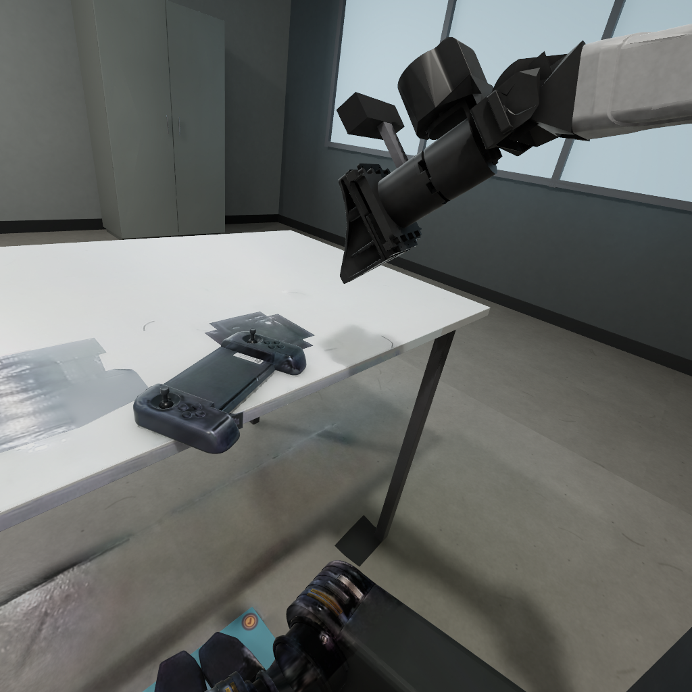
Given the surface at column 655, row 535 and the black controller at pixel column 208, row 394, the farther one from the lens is the surface at column 655, row 535.
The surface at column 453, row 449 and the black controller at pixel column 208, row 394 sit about 1358mm from each other.
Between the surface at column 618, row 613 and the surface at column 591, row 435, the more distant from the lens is the surface at column 591, row 435.
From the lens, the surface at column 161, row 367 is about 522mm away.
